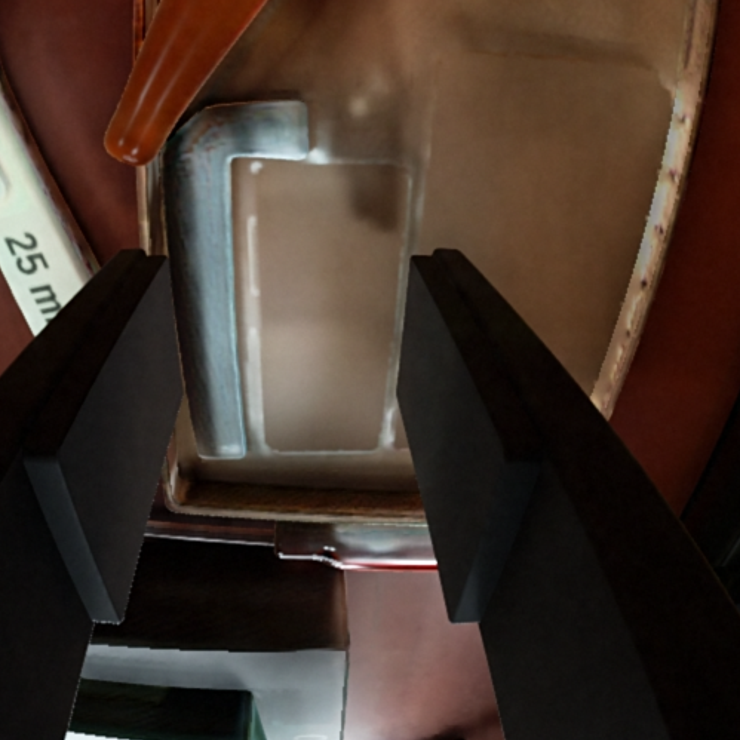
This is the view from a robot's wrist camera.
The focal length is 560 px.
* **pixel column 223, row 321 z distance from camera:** 9.7 cm
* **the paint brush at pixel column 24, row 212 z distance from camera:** 7.9 cm
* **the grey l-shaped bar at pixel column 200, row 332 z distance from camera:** 9.7 cm
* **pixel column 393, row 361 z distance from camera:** 10.7 cm
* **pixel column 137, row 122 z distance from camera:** 6.5 cm
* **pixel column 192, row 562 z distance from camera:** 12.5 cm
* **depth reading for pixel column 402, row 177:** 8.9 cm
